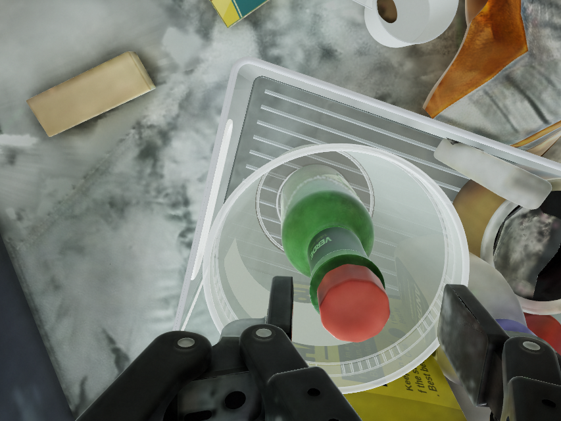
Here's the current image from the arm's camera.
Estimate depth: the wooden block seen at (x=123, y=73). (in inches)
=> 11.9
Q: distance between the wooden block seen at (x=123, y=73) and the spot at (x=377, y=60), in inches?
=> 6.5
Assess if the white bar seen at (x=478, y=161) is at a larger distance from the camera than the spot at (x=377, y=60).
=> no
